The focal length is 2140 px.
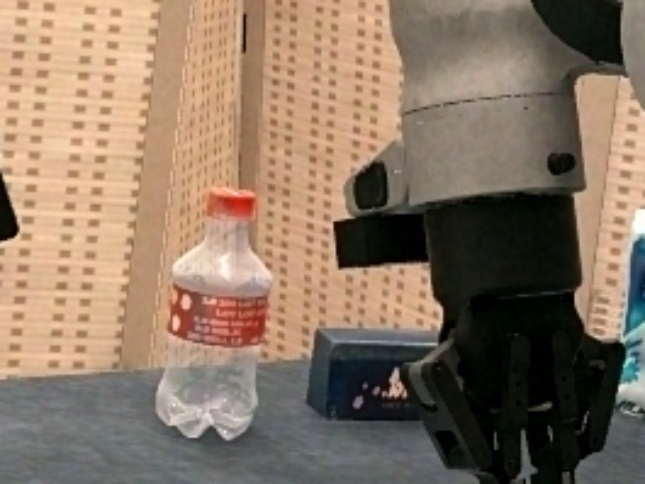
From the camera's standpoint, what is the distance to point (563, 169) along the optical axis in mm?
1030

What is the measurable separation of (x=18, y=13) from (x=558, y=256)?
37.29 inches

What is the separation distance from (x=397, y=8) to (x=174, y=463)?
0.350m

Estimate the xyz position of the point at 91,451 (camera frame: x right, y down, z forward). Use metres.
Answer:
(-0.138, 0.125, 1.274)

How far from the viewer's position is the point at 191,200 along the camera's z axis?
2.246 metres

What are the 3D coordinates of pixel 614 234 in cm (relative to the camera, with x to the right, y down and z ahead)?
(27.8, -0.7, 205.1)

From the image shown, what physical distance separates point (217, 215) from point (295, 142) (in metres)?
1.075

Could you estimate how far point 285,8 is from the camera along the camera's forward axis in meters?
2.356

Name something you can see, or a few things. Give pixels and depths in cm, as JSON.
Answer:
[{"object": "clear bottle", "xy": [217, 395], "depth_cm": 131.0}]

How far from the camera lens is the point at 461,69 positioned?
103.7 centimetres

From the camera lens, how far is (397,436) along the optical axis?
1386 millimetres

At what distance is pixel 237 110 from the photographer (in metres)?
2.393

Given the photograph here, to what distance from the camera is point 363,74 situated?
7.513 ft

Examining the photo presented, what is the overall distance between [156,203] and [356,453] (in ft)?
2.205

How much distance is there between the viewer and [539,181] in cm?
103.2
